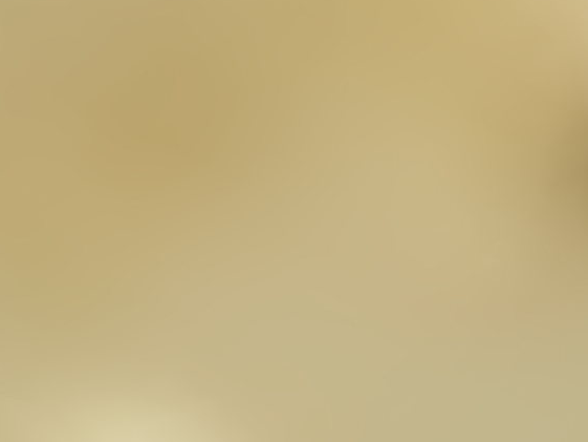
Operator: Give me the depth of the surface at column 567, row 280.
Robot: 36.7 centimeters
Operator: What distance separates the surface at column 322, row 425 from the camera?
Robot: 51.4 centimeters
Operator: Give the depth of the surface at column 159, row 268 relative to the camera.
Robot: 42.4 centimeters
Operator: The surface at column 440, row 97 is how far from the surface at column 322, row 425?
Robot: 39.2 centimeters
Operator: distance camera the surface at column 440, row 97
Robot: 30.8 centimeters
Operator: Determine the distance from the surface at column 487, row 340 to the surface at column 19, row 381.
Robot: 48.9 centimeters
